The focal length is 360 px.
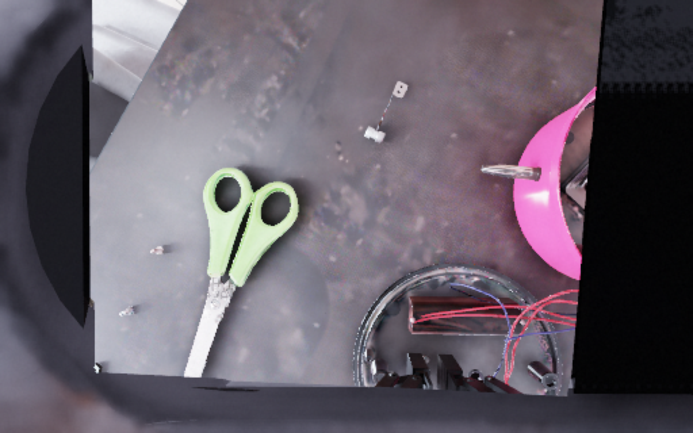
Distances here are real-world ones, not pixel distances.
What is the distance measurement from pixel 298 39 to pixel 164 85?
0.282 ft

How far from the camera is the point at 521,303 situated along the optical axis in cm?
20.5

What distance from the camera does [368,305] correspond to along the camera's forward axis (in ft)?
0.693

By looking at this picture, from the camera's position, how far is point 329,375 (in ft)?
0.693

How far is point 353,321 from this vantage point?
0.211 meters

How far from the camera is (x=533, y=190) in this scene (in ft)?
0.598

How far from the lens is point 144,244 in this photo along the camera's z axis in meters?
0.216

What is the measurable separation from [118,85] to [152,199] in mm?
370

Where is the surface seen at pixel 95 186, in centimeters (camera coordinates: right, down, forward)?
(-15.3, -1.9, 21.8)

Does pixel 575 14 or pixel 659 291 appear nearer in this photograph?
pixel 659 291

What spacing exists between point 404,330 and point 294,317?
0.212 ft

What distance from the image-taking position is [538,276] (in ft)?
0.684

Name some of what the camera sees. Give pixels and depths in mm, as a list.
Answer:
- green scissors (251, 240): 207 mm

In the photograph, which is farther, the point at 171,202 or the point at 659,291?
the point at 171,202

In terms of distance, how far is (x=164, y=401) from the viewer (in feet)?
0.060

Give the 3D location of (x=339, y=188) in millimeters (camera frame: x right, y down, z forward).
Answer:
(-4, -16, 213)

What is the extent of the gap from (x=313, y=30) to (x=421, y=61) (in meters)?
0.068
